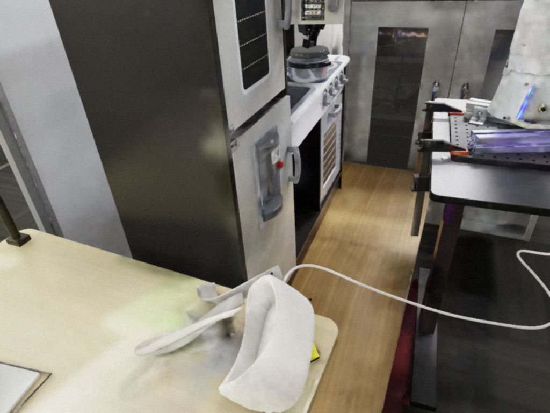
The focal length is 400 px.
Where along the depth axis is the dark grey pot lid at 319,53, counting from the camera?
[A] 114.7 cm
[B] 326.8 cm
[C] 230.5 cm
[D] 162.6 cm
[A] 114.7 cm

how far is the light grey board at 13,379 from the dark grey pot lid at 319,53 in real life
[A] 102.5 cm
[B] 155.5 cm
[A] 102.5 cm

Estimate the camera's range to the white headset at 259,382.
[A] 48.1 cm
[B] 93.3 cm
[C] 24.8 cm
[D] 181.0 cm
[A] 48.1 cm

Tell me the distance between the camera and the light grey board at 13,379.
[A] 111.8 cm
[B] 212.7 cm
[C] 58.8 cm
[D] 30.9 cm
[C] 58.8 cm

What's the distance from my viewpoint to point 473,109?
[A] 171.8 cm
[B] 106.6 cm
[B] 106.6 cm

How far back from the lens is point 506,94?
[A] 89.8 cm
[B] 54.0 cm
[A] 89.8 cm

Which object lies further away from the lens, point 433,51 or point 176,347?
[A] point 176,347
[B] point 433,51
[B] point 433,51

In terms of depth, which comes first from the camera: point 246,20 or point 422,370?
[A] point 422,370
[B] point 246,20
[B] point 246,20

